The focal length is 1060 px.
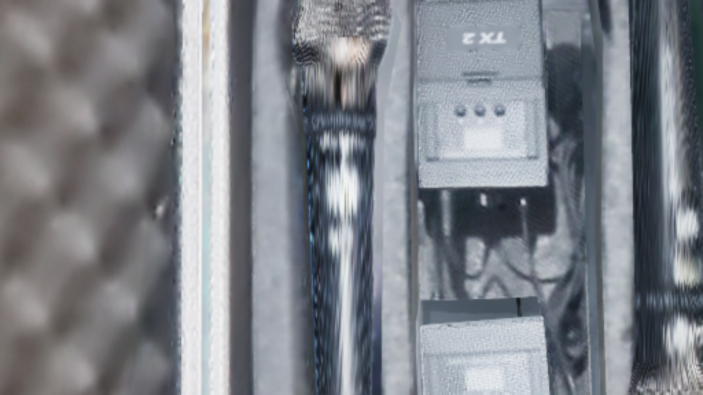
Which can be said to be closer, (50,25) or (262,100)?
(50,25)

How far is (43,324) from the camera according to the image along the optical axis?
1.254ft

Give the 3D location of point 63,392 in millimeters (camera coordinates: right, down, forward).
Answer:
(-106, 72, 389)

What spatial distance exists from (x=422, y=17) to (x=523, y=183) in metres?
0.093

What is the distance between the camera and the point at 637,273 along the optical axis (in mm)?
477

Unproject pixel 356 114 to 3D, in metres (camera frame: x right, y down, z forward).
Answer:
(0.002, -0.039, 0.493)

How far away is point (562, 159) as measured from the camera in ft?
1.643

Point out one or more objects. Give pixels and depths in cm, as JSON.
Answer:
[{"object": "black microphone", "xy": [332, 92], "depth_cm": 49.1}, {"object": "grey foam insert", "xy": [278, 181], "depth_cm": 49.2}, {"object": "thin dark cords", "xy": [537, 233], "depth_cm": 49.7}, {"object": "grey bodypack", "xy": [486, 43], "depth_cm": 49.6}]

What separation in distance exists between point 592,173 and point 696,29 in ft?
0.273

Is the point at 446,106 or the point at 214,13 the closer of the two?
the point at 214,13

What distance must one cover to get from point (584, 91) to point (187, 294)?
22.1cm

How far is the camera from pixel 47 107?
0.388m

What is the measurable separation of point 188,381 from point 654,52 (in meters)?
0.257

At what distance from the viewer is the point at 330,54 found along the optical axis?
0.490 m

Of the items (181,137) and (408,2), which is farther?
(408,2)

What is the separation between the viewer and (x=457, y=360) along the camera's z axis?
1.573 feet

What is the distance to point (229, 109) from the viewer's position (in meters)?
0.459

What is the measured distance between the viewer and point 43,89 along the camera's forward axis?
38.7cm
